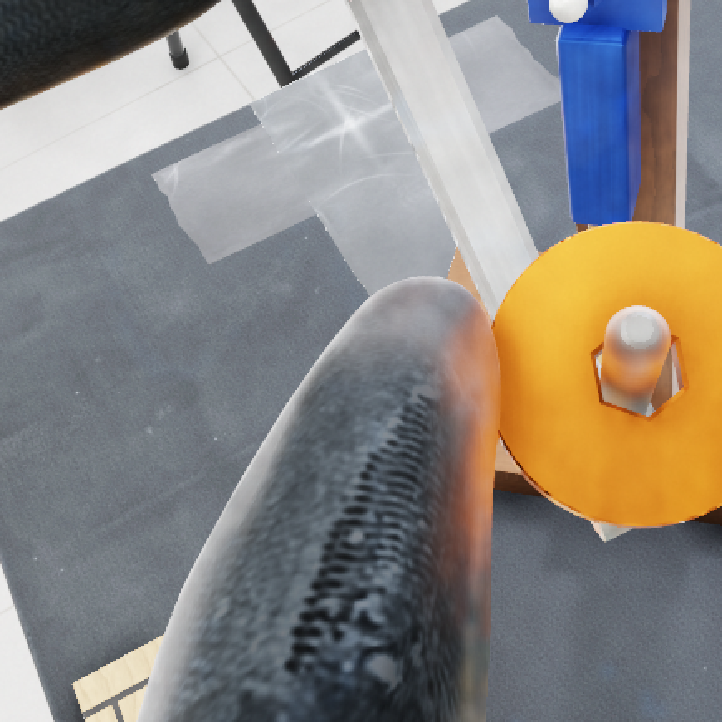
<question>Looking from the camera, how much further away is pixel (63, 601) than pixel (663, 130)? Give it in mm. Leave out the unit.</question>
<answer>137</answer>
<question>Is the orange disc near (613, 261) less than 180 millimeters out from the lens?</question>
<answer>Yes.</answer>
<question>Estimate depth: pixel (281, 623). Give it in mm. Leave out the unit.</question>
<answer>61</answer>
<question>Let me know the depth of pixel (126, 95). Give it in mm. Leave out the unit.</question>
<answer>1722</answer>
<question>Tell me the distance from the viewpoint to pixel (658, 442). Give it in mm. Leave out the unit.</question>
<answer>102</answer>
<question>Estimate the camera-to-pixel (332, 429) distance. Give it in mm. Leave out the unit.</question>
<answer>73</answer>
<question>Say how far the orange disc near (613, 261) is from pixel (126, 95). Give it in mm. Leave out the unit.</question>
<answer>1689</answer>
